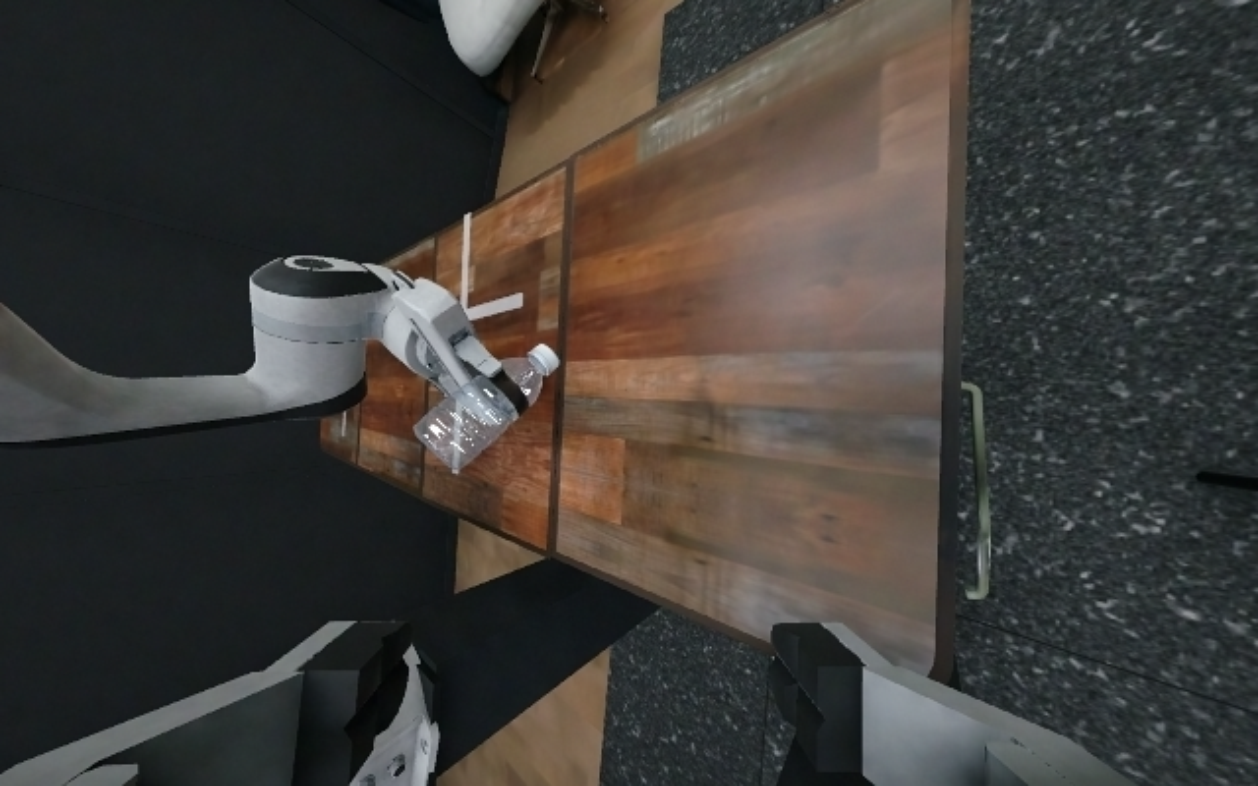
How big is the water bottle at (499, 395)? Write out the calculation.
Physical size: about 13.6 cm
Endpoints: (432, 451), (540, 362)
Size in the image = sqrt((540 - 432)^2 + (451 - 362)^2) = 140 px
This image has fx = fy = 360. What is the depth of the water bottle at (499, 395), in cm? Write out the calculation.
Depth = focal length * physical size / size in the image = 360 * 13.6 / 140 = 35.0 cm
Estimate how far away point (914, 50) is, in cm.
29.3
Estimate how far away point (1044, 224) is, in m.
0.711
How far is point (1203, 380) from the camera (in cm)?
59.4
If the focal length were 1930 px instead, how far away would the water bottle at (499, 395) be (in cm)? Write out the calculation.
Depth = focal length * physical size / size in the image = 1930 * 13.6 / 140 = 187.5 cm
